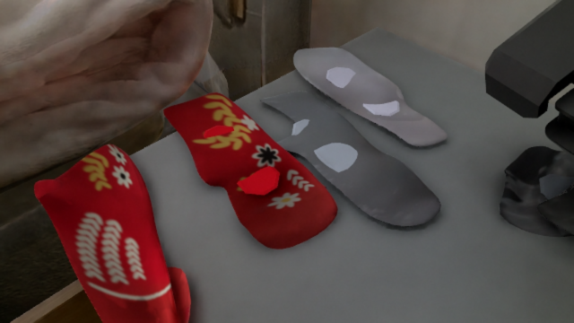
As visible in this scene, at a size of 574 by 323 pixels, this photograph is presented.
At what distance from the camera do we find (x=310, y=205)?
0.762 ft

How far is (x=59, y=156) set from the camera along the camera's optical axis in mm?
290

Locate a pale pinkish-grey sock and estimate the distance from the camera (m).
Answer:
(334, 65), 0.344 m

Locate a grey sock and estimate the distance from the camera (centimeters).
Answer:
[372, 185], 24.5 centimeters

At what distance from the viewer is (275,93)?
32.4cm

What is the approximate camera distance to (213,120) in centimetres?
29.5

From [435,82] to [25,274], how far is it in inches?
17.45

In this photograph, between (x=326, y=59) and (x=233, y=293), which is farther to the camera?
(x=326, y=59)

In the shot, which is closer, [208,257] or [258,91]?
[208,257]

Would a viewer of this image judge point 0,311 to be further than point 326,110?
Yes

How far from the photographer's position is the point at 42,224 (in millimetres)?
367

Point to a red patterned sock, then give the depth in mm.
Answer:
(257, 196), 245 mm

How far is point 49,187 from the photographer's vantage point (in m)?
0.247

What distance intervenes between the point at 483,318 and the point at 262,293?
0.382 ft

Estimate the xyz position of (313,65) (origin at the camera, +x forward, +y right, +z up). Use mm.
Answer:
(346, 25, 91)

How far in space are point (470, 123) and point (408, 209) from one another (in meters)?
0.111

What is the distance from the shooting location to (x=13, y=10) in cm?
22.0

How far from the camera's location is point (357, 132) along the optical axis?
0.917 feet

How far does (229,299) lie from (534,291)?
16.6 cm

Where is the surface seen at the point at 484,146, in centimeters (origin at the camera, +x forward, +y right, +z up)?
(27.5, 14.8, 1.1)
